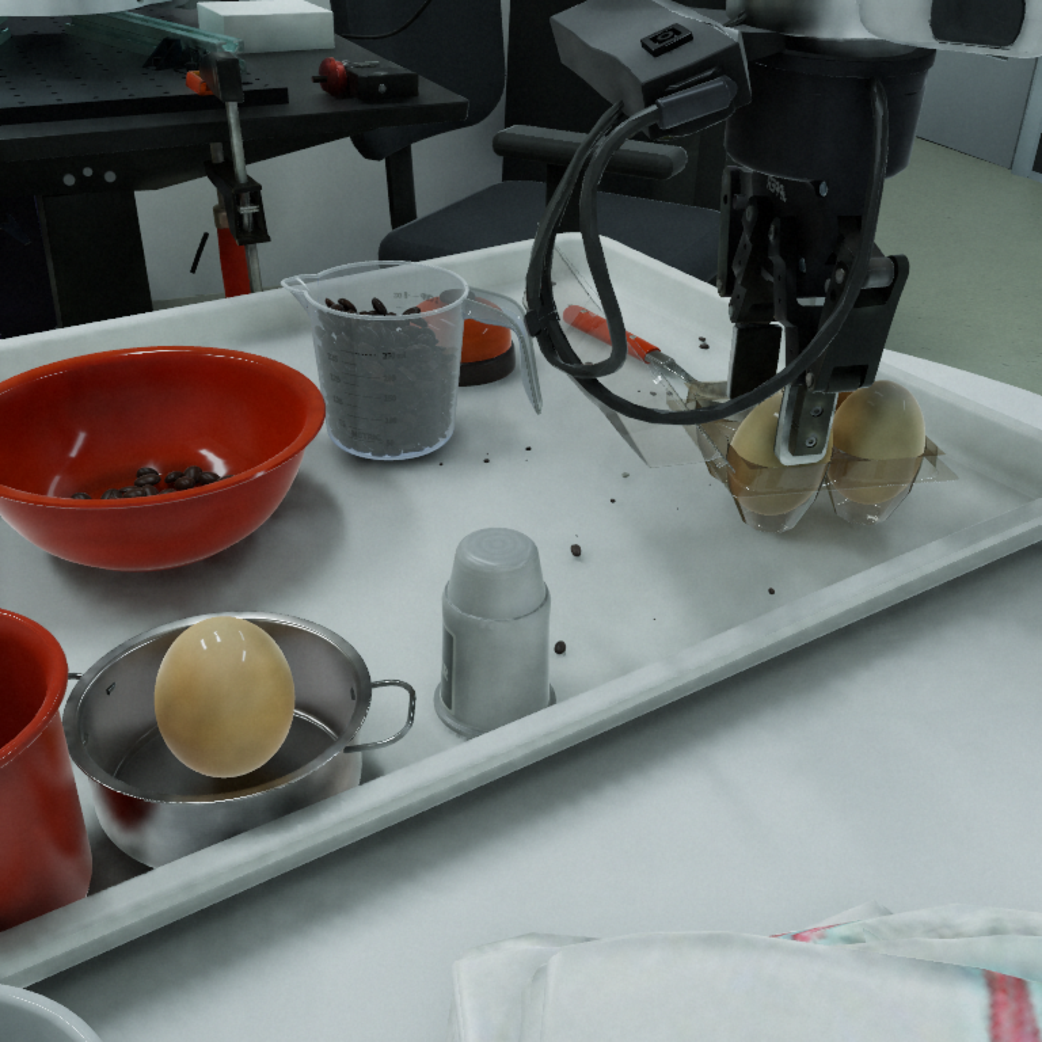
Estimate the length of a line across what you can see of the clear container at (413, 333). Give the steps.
True span ≈ 10.3 cm
Edge pixels: (391, 260), (447, 440)
Apparent span = sqrt((447 - 391)^2 + (440 - 260)^2) = 189 px
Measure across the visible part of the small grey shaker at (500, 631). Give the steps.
True span ≈ 3.8 cm
Edge pixels: (442, 635), (549, 629)
Apparent span = sqrt((549 - 442)^2 + (635 - 629)^2) = 107 px
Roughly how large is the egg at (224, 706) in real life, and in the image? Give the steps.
True span ≈ 5.5 cm
Edge pixels: (224, 615), (224, 777)
Apparent span = 777 - 615 = 162 px
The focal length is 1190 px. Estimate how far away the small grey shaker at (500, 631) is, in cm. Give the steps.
Depth = focal length * true span / apparent span = 1190 * 3.8 / 107 = 42.3 cm
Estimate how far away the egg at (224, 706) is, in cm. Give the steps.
Depth = focal length * true span / apparent span = 1190 * 5.5 / 162 = 40.4 cm
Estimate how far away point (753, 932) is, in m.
0.368
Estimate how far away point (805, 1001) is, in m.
0.248
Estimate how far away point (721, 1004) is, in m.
0.249
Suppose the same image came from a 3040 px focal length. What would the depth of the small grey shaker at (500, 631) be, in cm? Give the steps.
Depth = focal length * true span / apparent span = 3040 * 3.8 / 107 = 108.0 cm
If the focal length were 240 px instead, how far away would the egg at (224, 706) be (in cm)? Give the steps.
Depth = focal length * true span / apparent span = 240 * 5.5 / 162 = 8.1 cm
